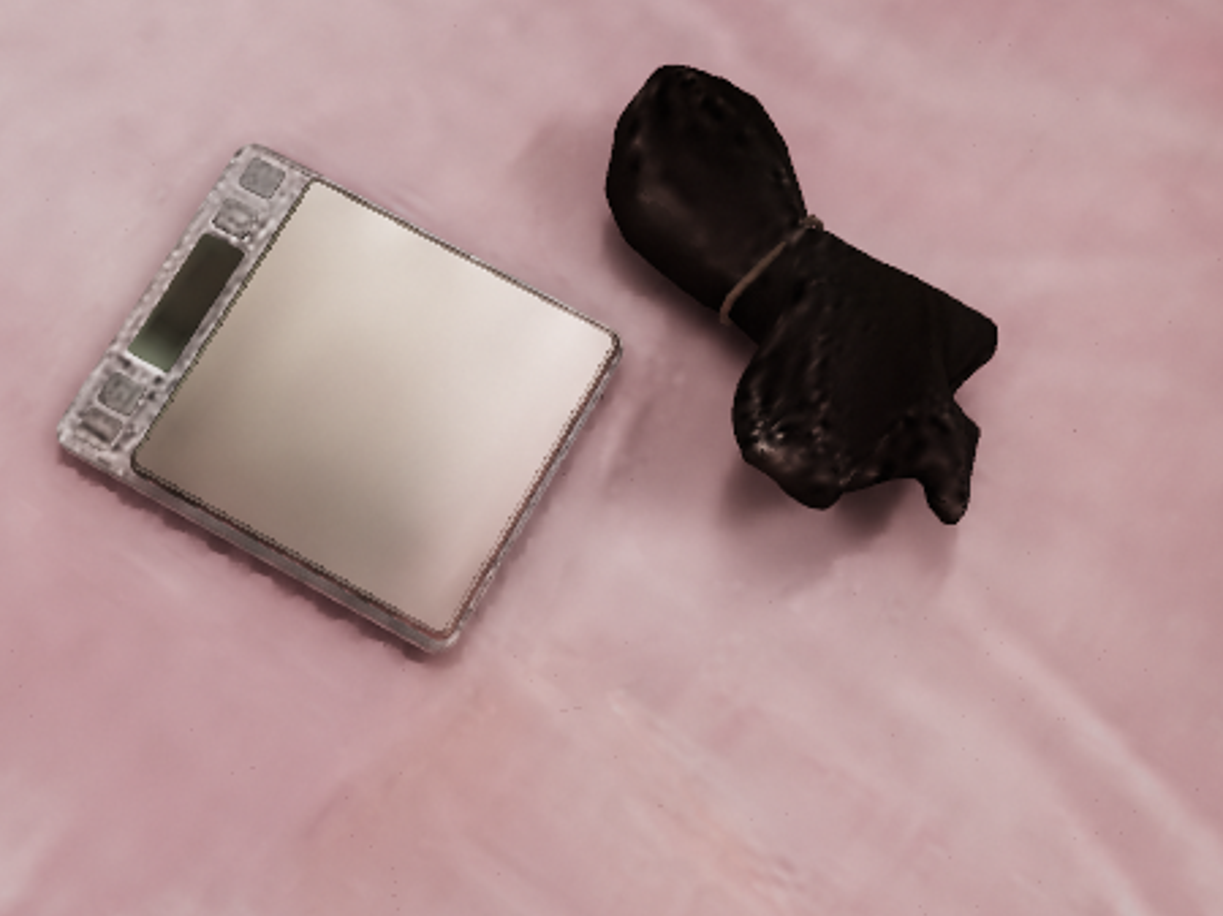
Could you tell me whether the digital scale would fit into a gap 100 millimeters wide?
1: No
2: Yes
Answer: 1
